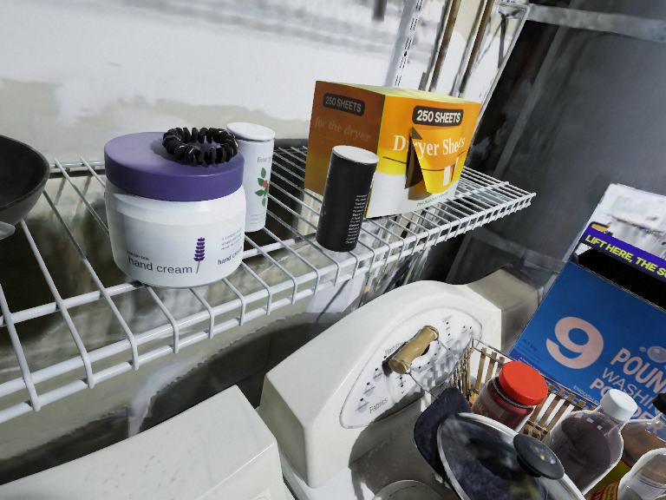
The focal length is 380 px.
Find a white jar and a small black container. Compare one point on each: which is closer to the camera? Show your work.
White jar: pixel (187, 243), depth ≈ 24.7 cm
Small black container: pixel (343, 223), depth ≈ 33.1 cm
Depths: 24.7 < 33.1
Closer: white jar
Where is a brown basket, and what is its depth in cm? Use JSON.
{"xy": [414, 345], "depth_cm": 53.5}
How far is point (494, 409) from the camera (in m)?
0.521
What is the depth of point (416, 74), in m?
0.795
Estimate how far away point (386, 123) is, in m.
0.360
